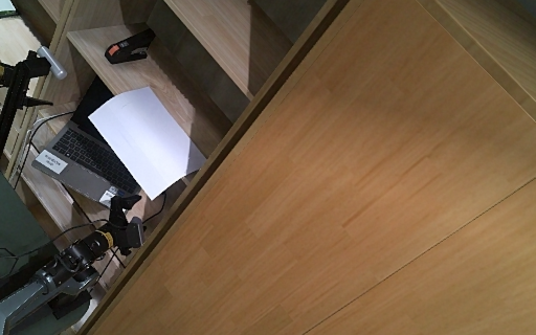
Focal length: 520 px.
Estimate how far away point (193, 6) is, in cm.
124.3
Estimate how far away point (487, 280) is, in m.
0.863
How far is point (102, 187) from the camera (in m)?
1.616
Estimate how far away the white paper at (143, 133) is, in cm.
146.1
